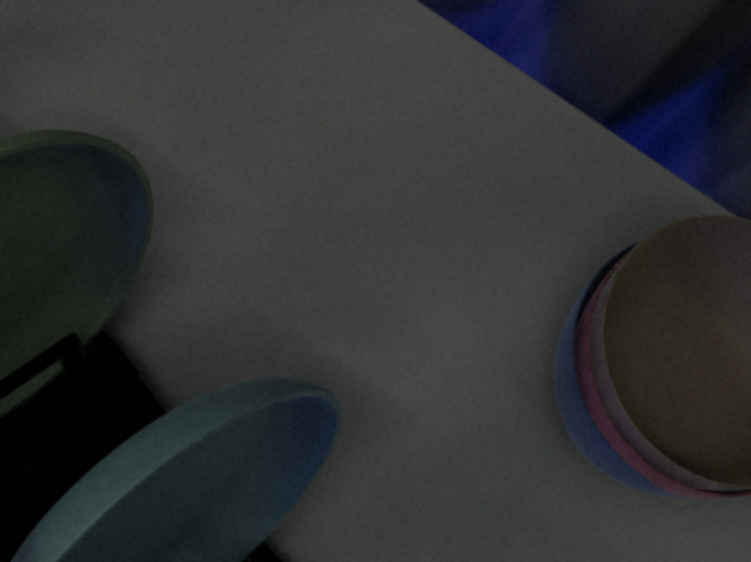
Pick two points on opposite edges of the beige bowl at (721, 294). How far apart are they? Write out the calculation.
Actual span ≈ 14.7 cm
Edges: (725, 215), (725, 490)
Span in pixels = 490 − 215 = 275 px
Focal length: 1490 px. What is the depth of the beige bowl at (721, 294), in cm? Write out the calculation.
Depth = focal length × actual span / span in pixels = 1490 × 14.7 / 275 = 79.6 cm
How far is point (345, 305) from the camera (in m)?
0.841
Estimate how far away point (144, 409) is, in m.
0.781
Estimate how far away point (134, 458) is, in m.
0.593
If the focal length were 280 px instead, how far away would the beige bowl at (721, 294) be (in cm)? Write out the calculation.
Depth = focal length × actual span / span in pixels = 280 × 14.7 / 275 = 15.0 cm
